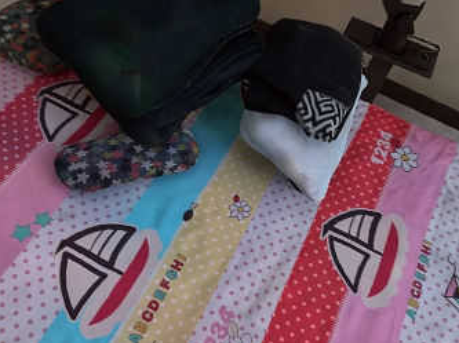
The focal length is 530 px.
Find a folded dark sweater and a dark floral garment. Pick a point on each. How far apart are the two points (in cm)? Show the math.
Folded dark sweater: pixel (171, 19), depth: about 87.1 cm
Dark floral garment: pixel (109, 157), depth: about 91.1 cm
Offset across the image: about 25.6 cm
Depth offset = 91.1 - 87.1 = 4.0 cm
Total distance = sqrt(offset across the image^2 + depth offset^2) = sqrt(25.6^2 + 4.0^2) = 25.9 cm
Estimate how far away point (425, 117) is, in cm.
187.5
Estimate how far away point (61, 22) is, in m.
0.838
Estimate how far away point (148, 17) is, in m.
0.865
